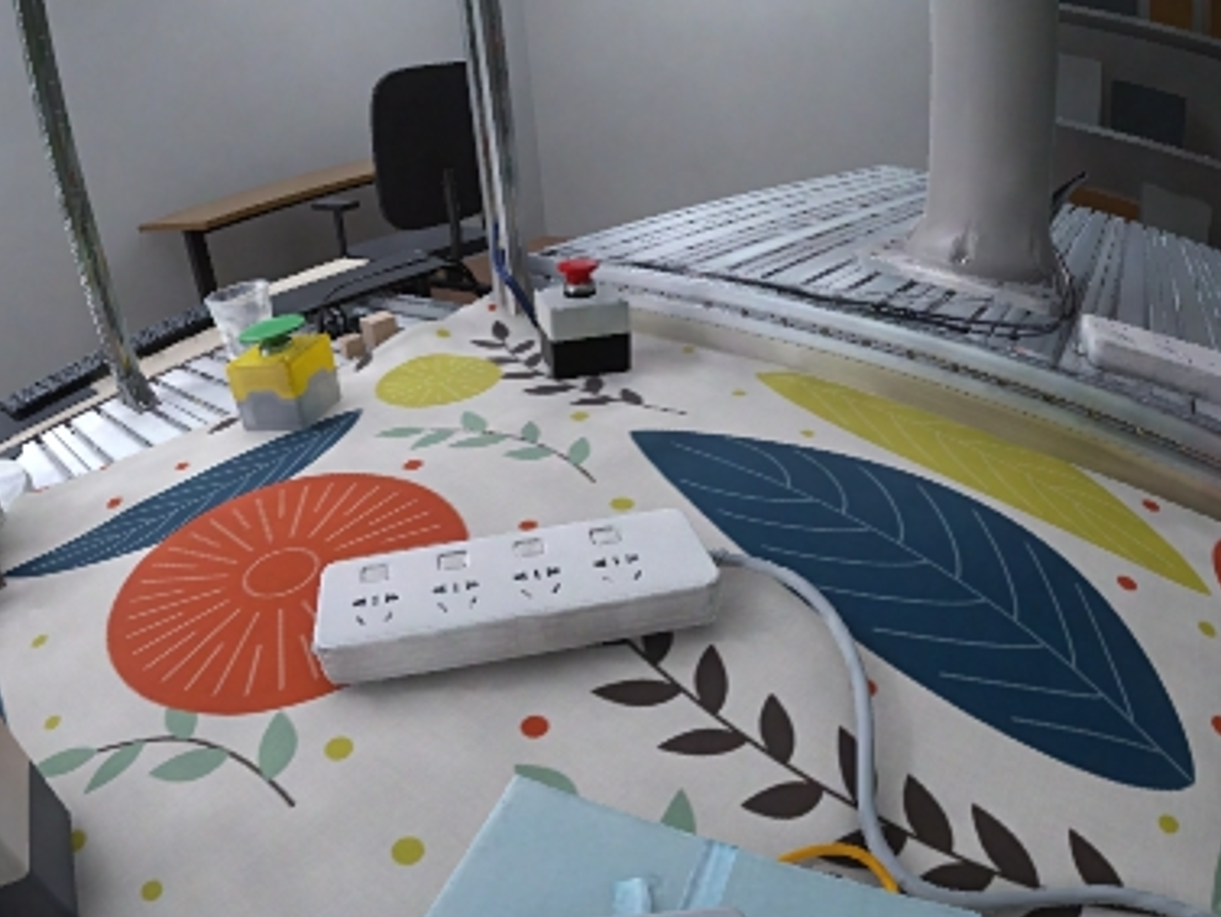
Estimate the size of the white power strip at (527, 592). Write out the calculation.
Actual size ≈ 21.8 cm
Edge pixels: (314, 628), (725, 559)
Size in the image = √((725 - 314)² + (628 - 559)²) = 417 px
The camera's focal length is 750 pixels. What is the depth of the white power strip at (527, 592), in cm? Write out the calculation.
Depth = focal length × actual size / size in the image = 750 × 21.8 / 417 = 39.2 cm
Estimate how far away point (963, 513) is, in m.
0.433
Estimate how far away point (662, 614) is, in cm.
36.7
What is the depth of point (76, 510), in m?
0.555
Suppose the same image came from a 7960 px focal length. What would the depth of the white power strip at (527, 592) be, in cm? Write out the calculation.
Depth = focal length × actual size / size in the image = 7960 × 21.8 / 417 = 416.1 cm
